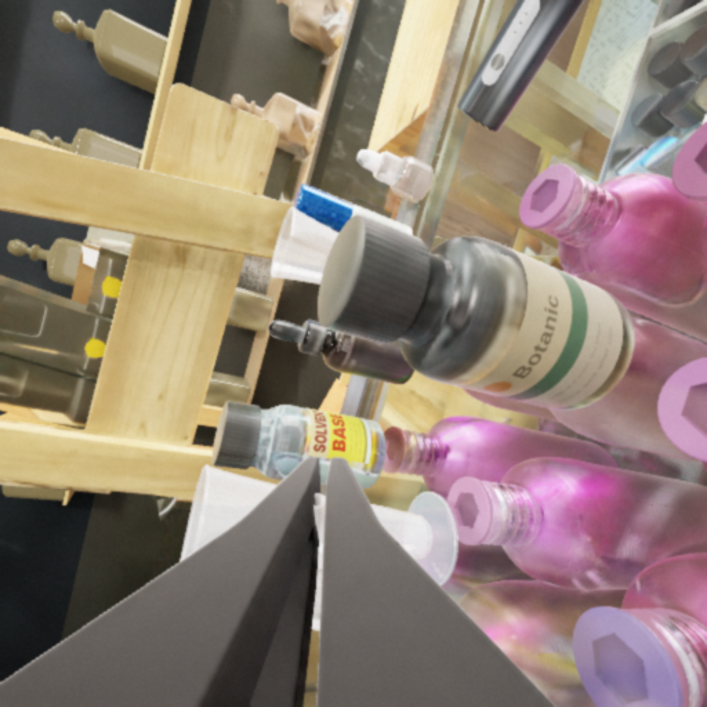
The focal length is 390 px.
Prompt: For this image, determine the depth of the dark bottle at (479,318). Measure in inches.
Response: Close to 4.5 inches.

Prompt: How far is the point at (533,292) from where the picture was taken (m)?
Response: 0.119 metres.

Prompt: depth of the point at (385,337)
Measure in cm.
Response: Maybe 12.1 centimetres.

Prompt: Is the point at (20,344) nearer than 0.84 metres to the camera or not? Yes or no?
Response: Yes

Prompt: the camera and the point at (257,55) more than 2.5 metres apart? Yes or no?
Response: No

